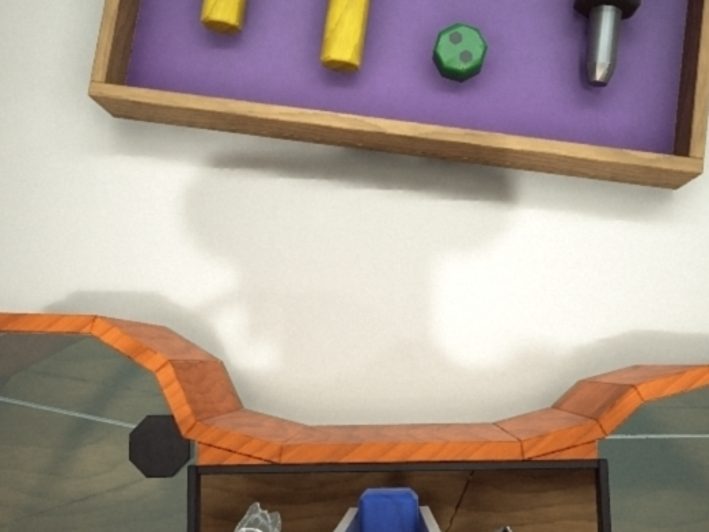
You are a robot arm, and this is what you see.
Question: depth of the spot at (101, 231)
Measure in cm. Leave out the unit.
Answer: 25.9

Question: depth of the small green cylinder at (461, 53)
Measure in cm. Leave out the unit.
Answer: 24.4

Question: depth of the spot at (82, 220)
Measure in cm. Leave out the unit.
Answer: 26.0

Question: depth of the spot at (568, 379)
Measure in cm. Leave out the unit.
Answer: 24.8

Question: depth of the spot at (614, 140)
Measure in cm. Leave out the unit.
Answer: 24.8

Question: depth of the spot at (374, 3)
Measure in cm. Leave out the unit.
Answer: 25.6

